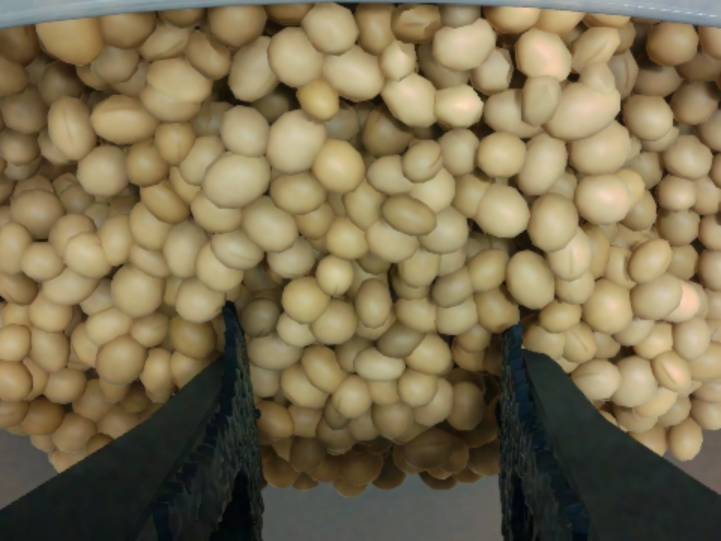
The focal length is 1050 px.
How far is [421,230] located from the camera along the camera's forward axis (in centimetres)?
14.1

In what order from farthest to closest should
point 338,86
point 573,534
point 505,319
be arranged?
point 505,319 > point 338,86 > point 573,534

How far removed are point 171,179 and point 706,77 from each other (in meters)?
0.076

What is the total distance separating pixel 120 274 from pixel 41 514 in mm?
58

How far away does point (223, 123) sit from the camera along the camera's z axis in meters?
0.142

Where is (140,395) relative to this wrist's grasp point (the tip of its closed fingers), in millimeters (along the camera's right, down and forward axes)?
(-39, 3, 3)

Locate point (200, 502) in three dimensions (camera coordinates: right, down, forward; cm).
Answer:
(-1.8, 2.7, 12.0)

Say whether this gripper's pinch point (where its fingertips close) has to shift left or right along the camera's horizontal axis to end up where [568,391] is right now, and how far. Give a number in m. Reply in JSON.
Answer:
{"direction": "right", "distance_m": 0.026}

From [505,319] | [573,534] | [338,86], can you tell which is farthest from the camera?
[505,319]

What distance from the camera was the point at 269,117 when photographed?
148 mm

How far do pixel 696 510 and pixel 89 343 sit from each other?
0.098 meters

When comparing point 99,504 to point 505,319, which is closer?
point 99,504

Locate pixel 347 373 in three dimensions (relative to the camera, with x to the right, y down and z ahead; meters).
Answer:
(-0.002, 0.016, 0.167)

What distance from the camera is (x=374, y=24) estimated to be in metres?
0.133

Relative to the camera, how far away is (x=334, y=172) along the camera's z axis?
14.1cm

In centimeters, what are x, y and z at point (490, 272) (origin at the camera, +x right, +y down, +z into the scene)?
(1.9, 0.0, 15.2)

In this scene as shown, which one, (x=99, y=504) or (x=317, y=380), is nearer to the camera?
(x=99, y=504)

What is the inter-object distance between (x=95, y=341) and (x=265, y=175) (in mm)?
43

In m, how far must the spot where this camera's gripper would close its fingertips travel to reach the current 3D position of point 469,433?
0.019

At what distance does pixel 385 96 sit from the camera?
0.138 m

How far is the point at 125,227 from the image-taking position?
156 millimetres

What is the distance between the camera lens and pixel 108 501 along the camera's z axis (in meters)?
0.109

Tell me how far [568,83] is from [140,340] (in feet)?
0.248

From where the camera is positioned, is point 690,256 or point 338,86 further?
point 690,256

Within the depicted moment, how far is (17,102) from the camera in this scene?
14.9 cm

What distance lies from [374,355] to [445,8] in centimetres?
5.5
